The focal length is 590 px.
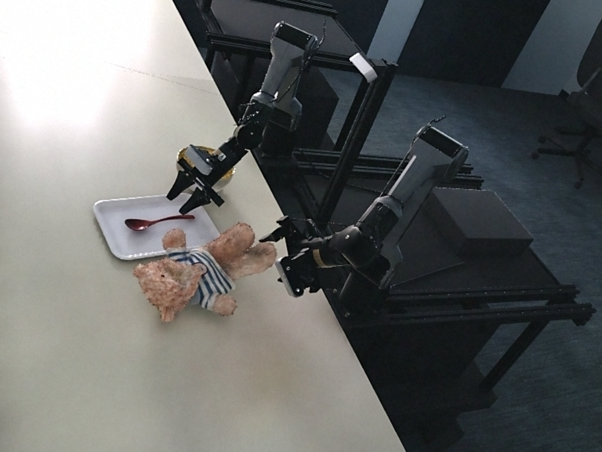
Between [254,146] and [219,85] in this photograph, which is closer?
[254,146]

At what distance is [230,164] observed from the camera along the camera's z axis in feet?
4.499

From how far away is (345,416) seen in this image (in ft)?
3.737

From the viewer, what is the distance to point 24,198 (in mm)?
1314

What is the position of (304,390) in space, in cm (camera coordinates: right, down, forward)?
(0.7, 32.1, 115.5)

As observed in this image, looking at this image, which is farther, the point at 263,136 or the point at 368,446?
the point at 263,136

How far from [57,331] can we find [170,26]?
1511 mm

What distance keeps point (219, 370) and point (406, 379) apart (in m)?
0.954

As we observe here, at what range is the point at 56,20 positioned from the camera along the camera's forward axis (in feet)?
6.548

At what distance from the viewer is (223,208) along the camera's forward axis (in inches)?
59.38

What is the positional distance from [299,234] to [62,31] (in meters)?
1.289

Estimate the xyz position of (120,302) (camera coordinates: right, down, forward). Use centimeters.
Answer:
(-35.9, 15.2, 117.7)

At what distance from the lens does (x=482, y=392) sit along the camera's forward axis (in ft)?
6.566

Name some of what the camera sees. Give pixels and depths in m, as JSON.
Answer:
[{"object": "dark grey box", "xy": [446, 209], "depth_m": 1.727}, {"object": "reddish-brown wooden spoon", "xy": [128, 223], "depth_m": 1.336}, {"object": "teddy bear", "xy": [196, 274], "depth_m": 1.160}]

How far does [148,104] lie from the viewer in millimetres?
1775

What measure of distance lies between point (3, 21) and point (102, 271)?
1.128m

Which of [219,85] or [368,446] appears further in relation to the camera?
[219,85]

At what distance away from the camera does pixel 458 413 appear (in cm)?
204.6
